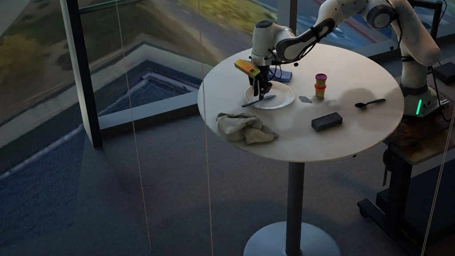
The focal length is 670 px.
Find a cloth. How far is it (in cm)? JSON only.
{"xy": [255, 133], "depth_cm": 271.1}
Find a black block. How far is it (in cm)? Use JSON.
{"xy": [333, 118], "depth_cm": 279.9}
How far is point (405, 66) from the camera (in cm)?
300.4
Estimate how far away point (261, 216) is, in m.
3.918
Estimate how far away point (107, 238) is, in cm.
380.4
